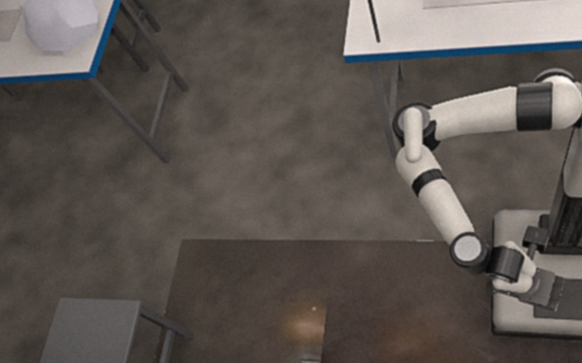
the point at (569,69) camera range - 251.5 cm
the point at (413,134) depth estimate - 102.6 cm
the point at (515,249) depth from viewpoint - 90.7 cm
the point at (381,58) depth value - 194.2 cm
